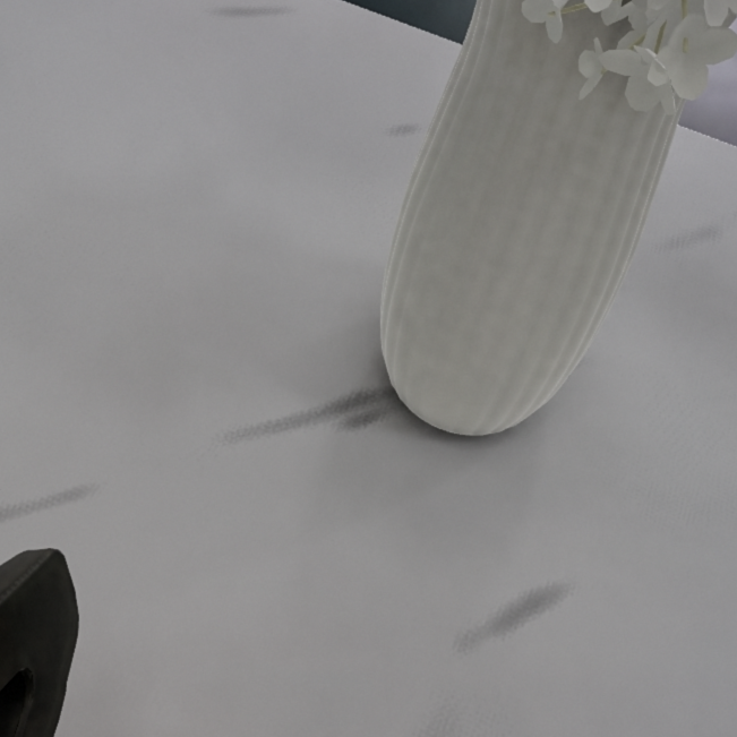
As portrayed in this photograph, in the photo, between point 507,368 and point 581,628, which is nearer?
point 507,368

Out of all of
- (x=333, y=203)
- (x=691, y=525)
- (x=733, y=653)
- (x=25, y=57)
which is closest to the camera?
(x=733, y=653)

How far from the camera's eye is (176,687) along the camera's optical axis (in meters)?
0.303

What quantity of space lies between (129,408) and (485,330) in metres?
0.175

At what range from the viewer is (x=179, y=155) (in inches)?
17.64

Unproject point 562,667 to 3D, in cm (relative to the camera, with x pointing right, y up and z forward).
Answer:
(7.9, -12.2, 31.9)

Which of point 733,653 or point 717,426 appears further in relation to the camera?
point 717,426

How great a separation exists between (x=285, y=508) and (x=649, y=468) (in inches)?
6.78

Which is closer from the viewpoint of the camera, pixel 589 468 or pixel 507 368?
pixel 507 368

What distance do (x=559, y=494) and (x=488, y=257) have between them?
0.480 feet

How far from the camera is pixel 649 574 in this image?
34.3cm

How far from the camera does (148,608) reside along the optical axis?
0.318 meters

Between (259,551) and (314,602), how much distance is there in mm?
32

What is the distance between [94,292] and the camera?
39.4cm

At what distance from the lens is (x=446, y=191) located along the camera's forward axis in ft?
0.839

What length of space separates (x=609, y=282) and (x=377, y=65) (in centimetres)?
29.3

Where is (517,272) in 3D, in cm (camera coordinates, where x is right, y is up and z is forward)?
(5.0, 3.2, 25.9)

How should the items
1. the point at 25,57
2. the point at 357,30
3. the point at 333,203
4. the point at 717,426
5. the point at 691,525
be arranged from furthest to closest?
the point at 357,30 → the point at 25,57 → the point at 333,203 → the point at 717,426 → the point at 691,525

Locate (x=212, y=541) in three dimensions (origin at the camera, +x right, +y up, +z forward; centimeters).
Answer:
(-6.6, -7.3, 33.4)

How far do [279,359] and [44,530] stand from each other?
128mm

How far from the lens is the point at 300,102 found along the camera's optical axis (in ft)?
1.575

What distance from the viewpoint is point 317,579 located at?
0.329 meters

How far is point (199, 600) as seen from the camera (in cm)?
32.1
